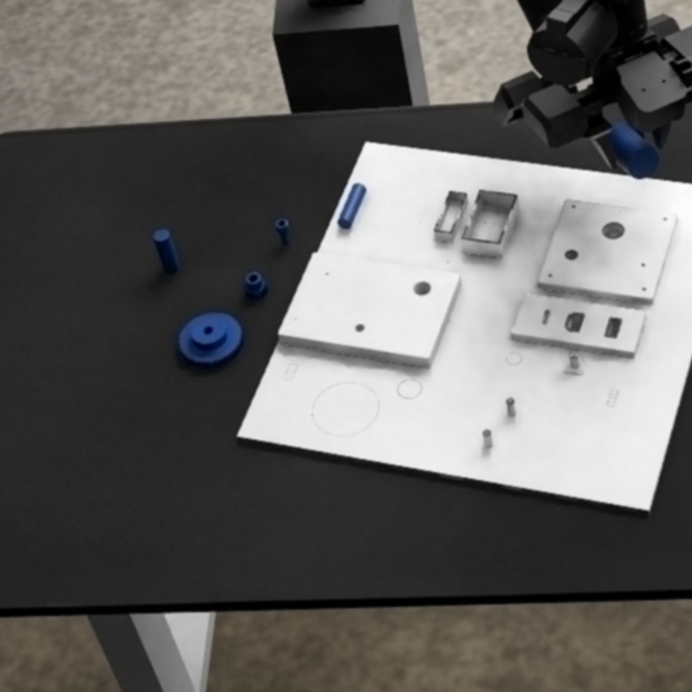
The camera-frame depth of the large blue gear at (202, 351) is 6.3ft.
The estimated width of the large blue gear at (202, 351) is 0.2ft.
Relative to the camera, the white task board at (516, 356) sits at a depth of 6.1ft.
